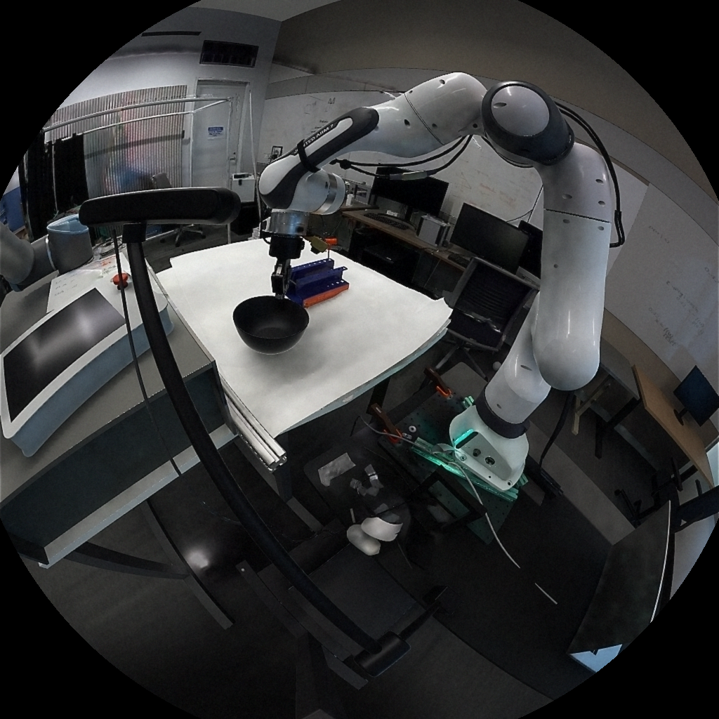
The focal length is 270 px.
Looking through the camera, the black bowl located at [248, 319] is about 24 inches away.
The actual distance between the spot at [392, 526] and the spot at [312, 207] is close to 24 inches.
The spot at [471, 110] and the white rounded gadget located at [378, 530] sit about 26 inches from each other.
The white rounded gadget located at [378, 530] has a depth from the camera of 16 inches.
The z-distance from the camera to the spot at [312, 207] is 18 inches.
Of the spot at [471, 110] and the spot at [392, 526], the camera is closer to the spot at [471, 110].
Measured from the camera, the farther of the spot at [248, 508] and the spot at [286, 270] is the spot at [286, 270].
